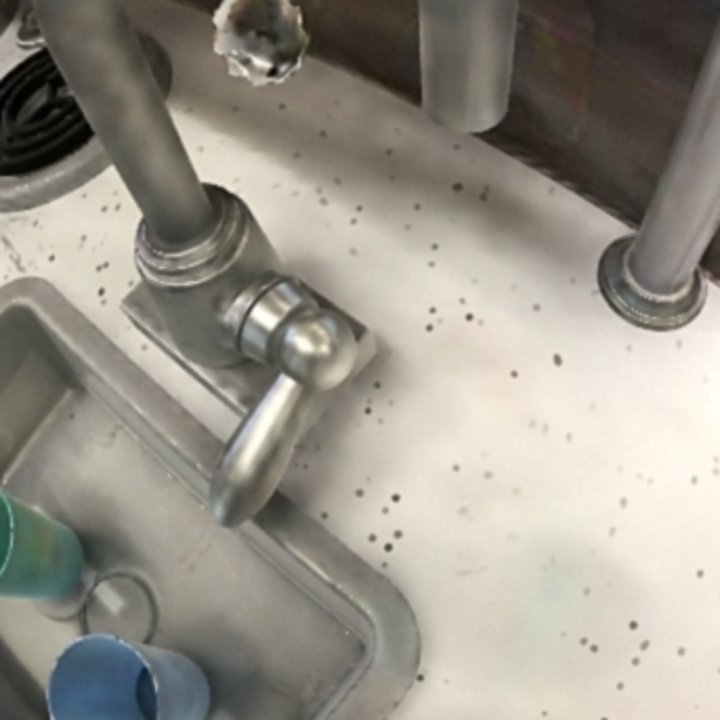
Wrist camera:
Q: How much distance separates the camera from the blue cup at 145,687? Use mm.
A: It's roughly 266 mm from the lens.
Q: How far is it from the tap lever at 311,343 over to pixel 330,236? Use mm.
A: roughly 93 mm
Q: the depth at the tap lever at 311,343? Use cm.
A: Roughly 19.1 cm from the viewpoint.
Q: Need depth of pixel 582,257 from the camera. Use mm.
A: 254 mm, roughly.
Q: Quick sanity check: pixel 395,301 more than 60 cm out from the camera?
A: No.
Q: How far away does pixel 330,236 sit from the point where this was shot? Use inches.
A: Depth: 10.7 in.
